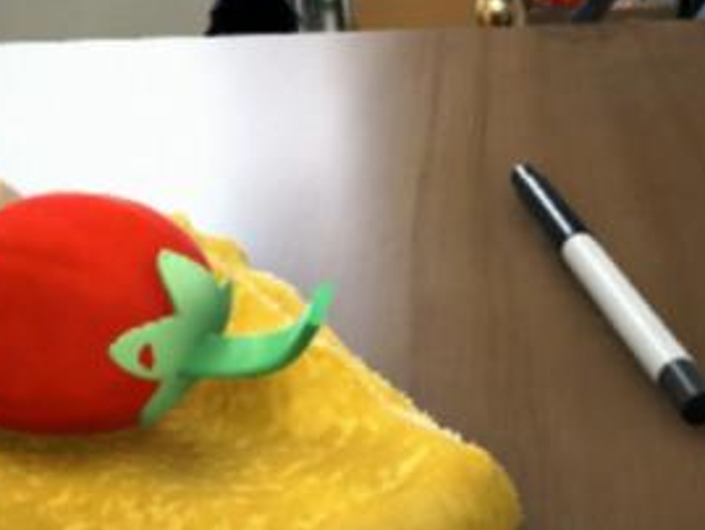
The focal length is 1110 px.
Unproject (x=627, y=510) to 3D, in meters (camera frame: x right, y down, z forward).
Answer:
(0.058, 0.051, 0.229)

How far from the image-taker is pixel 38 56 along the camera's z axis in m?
0.592

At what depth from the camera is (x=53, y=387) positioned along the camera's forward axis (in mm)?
202

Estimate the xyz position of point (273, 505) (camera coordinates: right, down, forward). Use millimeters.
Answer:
(-14, 43, 199)

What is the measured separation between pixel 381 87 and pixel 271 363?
312 millimetres

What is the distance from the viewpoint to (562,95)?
472 mm

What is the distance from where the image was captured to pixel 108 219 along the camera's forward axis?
0.210 meters

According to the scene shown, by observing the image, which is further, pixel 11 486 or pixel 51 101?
pixel 51 101

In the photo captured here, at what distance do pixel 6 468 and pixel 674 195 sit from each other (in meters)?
0.245

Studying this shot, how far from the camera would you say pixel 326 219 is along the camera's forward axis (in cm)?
37.5

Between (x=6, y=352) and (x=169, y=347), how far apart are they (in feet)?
0.093

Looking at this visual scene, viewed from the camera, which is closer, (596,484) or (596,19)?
(596,484)

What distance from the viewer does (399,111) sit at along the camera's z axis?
0.469 m

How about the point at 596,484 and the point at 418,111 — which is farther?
the point at 418,111

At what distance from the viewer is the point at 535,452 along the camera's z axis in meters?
0.250

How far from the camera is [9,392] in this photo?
7.99 inches

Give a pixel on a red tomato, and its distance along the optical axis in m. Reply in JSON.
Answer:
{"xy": [111, 331], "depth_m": 0.202}

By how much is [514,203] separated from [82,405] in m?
0.204
